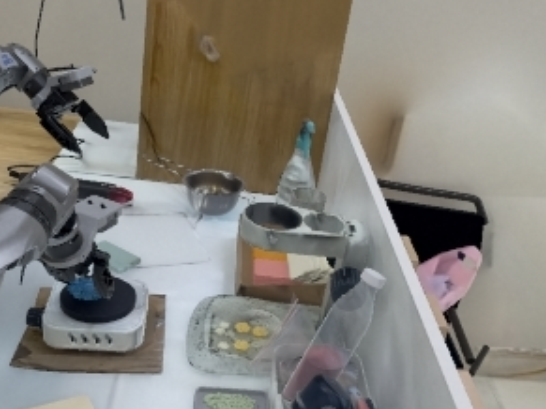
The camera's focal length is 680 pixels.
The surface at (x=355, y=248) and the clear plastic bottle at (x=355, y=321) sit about one hundred twenty-eight millimetres from each other.
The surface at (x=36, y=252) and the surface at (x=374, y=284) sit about three hundred ninety-five millimetres from each other.
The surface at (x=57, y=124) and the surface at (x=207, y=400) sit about five hundred fourteen millimetres from each other.
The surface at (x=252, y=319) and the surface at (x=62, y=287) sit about two hundred eighty-two millimetres from each other.
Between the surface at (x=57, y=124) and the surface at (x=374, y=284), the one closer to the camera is the surface at (x=374, y=284).
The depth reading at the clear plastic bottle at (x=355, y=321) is eight hundred forty-six millimetres.
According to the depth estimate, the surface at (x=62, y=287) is one thousand ten millimetres from the camera.
